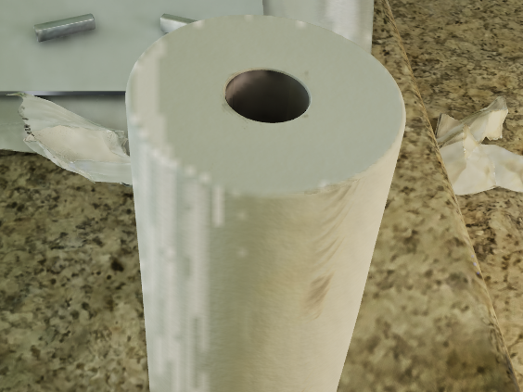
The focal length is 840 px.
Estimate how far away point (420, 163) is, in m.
0.775
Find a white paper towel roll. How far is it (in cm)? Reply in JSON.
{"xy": [292, 135], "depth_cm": 38.5}
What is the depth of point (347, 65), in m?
0.423
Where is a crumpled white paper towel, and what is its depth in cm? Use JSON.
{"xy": [59, 127], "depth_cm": 67.8}
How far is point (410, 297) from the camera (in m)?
0.674
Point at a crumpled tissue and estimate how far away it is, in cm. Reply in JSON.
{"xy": [466, 135], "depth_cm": 94.6}
